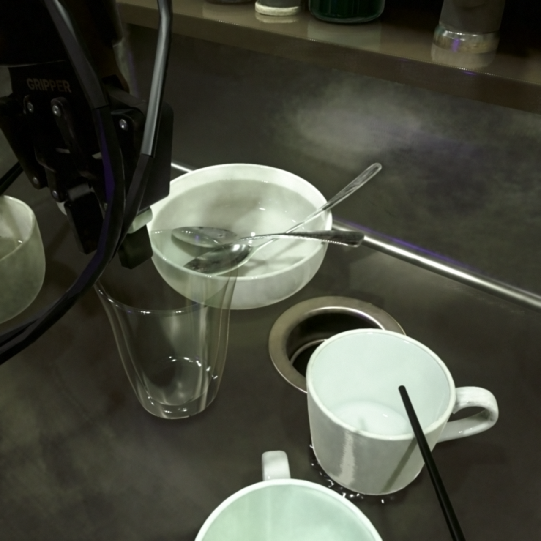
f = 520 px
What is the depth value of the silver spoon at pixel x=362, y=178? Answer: 0.448 metres
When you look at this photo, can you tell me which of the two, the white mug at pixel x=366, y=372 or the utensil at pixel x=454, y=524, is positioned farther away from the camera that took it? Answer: The white mug
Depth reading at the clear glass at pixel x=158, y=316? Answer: 0.290 metres
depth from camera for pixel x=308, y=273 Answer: 0.425 metres
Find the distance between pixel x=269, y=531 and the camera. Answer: 0.275 metres
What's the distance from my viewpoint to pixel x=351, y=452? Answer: 0.295 metres
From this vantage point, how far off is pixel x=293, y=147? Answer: 0.519 metres
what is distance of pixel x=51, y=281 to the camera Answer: 0.482 metres
